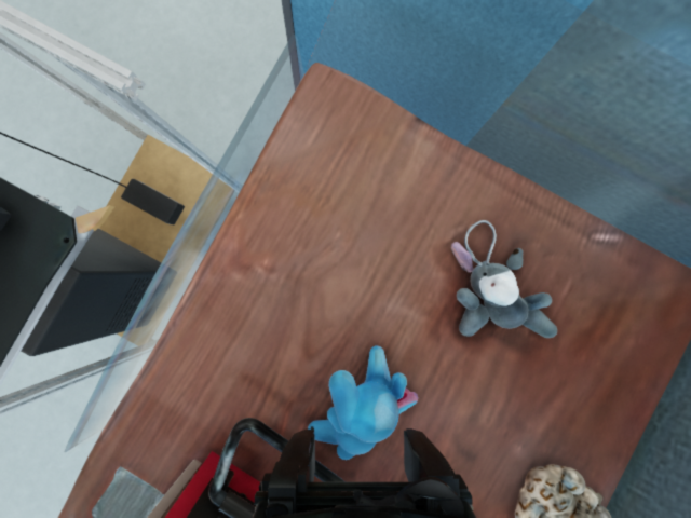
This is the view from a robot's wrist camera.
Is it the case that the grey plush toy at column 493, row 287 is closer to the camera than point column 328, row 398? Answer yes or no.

Yes.

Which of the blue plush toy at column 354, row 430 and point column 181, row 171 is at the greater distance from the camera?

Point column 181, row 171.

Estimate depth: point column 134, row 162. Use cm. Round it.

82 cm.

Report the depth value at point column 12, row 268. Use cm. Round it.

25 cm.

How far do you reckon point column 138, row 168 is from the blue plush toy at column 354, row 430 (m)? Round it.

0.90 m.

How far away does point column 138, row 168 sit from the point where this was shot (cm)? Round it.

82 cm.

